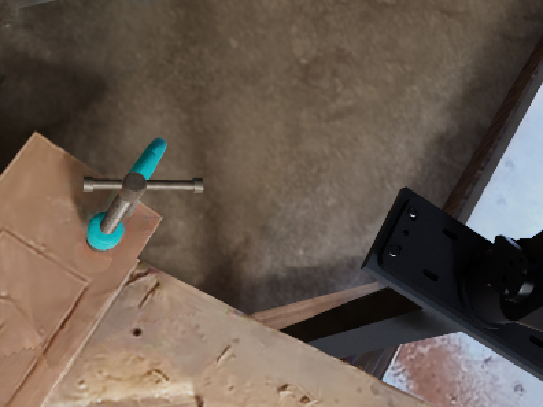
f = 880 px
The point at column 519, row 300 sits 61.4 centimeters from the camera.
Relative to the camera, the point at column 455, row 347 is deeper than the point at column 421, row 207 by 77.7 centimeters.
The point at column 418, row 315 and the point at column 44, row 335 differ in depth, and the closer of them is the point at column 44, row 335.
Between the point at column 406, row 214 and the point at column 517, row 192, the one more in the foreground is the point at column 406, row 214.
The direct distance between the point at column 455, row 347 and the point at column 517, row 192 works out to 32.1 centimeters.
